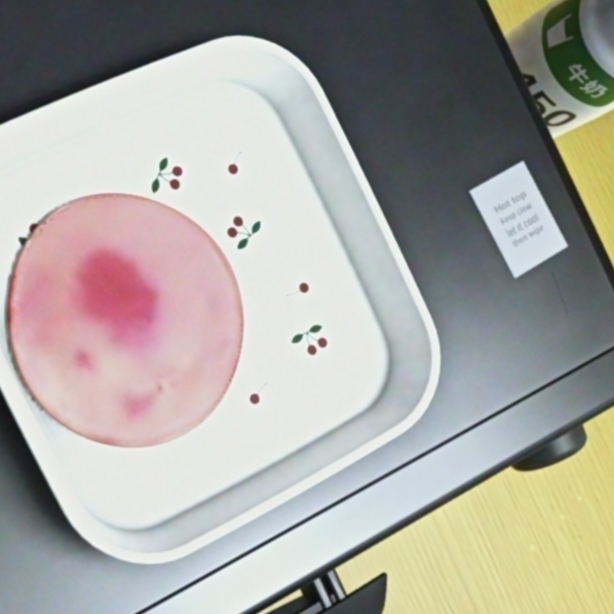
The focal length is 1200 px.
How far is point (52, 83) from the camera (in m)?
0.404
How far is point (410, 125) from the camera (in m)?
0.446
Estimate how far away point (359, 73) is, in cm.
44.2
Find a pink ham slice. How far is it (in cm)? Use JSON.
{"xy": [82, 286], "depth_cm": 39.3}
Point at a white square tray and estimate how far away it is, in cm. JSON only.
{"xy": [222, 147], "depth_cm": 41.7}
